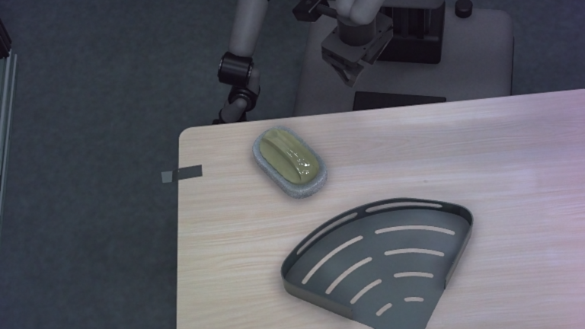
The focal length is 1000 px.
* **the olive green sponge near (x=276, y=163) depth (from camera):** 5.2 feet.
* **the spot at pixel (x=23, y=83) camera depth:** 8.5 feet.
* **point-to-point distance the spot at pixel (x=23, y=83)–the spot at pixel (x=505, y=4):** 4.1 feet.
